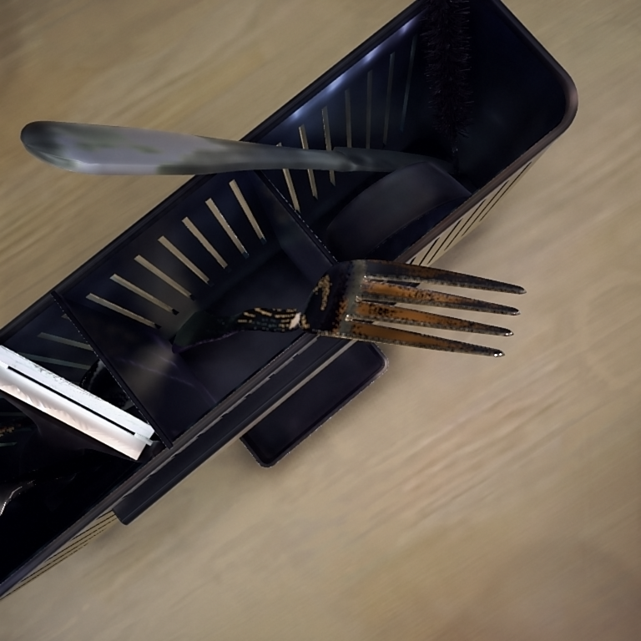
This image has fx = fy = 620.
- the straw brush located at (446,38)/the metal utensil located at (81,138) farther from lens: the straw brush
- the point at (224,391) observed depth: 0.289 m
- closest to lens, the point at (348,230) or the dark utensil located at (335,290): the dark utensil located at (335,290)
- Euclidean distance the point at (416,2) to the straw brush located at (446,38): 0.016 m
